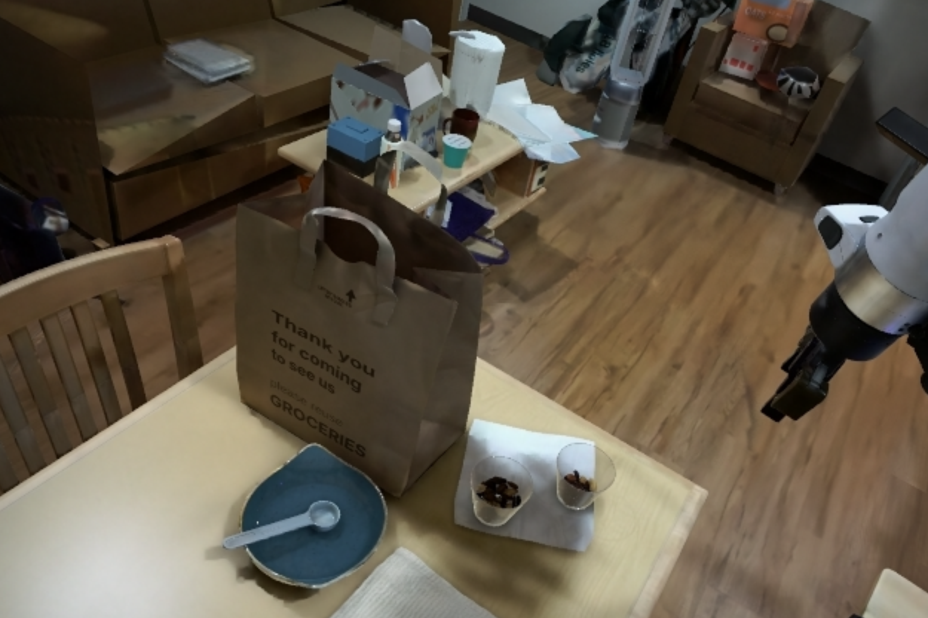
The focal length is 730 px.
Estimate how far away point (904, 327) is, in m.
0.599
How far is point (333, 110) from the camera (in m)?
2.343
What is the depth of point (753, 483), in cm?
225.7
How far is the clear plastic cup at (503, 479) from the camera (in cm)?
102.9
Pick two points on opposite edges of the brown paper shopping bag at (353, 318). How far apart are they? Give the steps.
Actual size ≈ 33.9 cm
Edge pixels: (234, 317), (480, 321)
Size in the image = sqrt((480 - 234)^2 + (321 - 317)^2) = 246 px
